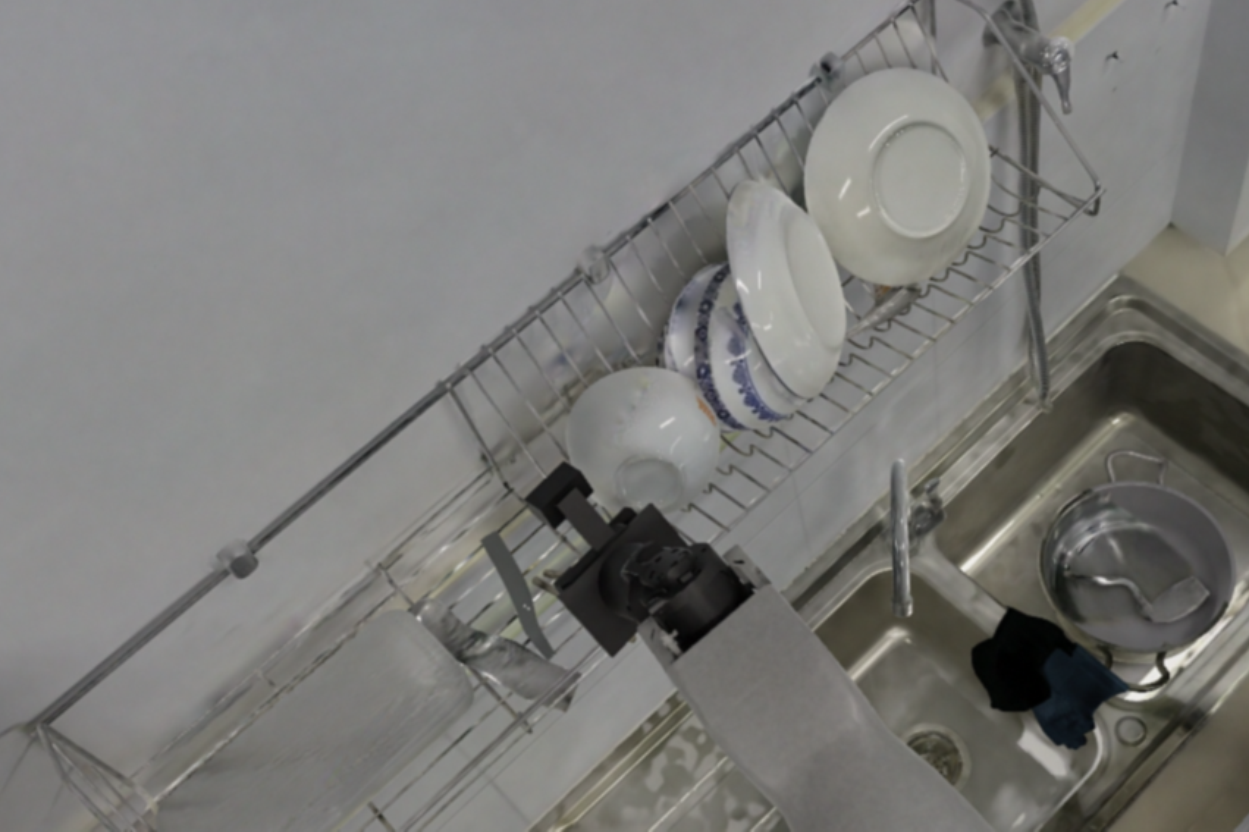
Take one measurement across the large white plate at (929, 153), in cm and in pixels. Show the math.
Actual span ≈ 20.4 cm
Edges: (897, 67), (897, 285)
Span in pixels = 285 - 67 = 218 px
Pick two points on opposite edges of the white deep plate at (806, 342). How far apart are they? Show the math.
Actual span ≈ 19.3 cm
Edges: (752, 180), (822, 388)
Span in pixels = √((822 - 752)² + (388 - 180)²) = 219 px
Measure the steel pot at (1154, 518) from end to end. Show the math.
Actual span ≈ 26.4 cm
Edges: (1068, 500), (1207, 631)
Span in pixels = √((1207 - 1068)² + (631 - 500)²) = 191 px
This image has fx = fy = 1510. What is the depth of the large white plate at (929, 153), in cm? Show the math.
Distance = focal length · actual span / span in pixels = 1510 · 20.4 / 218 = 141.3 cm
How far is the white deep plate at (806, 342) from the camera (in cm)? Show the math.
Distance = focal length · actual span / span in pixels = 1510 · 19.3 / 219 = 133.1 cm
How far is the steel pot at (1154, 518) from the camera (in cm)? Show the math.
Distance = focal length · actual span / span in pixels = 1510 · 26.4 / 191 = 208.7 cm
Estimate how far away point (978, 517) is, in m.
2.18
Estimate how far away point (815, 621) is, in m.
2.01
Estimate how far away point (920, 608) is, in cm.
209.7
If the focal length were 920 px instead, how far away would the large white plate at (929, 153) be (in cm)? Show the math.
Distance = focal length · actual span / span in pixels = 920 · 20.4 / 218 = 86.1 cm
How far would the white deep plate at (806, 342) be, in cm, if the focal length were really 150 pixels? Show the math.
Distance = focal length · actual span / span in pixels = 150 · 19.3 / 219 = 13.2 cm
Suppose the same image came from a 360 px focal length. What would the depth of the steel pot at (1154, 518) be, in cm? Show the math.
Distance = focal length · actual span / span in pixels = 360 · 26.4 / 191 = 49.8 cm
